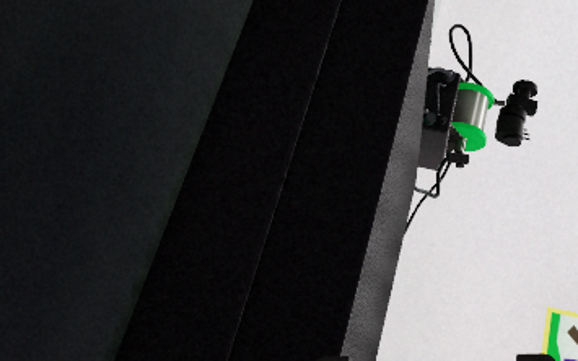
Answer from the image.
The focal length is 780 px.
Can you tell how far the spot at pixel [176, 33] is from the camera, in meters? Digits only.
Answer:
0.228
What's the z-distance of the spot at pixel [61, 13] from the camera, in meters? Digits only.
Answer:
0.169
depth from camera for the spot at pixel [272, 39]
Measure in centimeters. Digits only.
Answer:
30.8
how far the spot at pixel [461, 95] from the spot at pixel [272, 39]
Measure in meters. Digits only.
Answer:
0.858
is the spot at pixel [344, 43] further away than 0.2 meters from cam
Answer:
yes
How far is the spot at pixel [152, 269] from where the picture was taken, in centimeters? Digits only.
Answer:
27.3
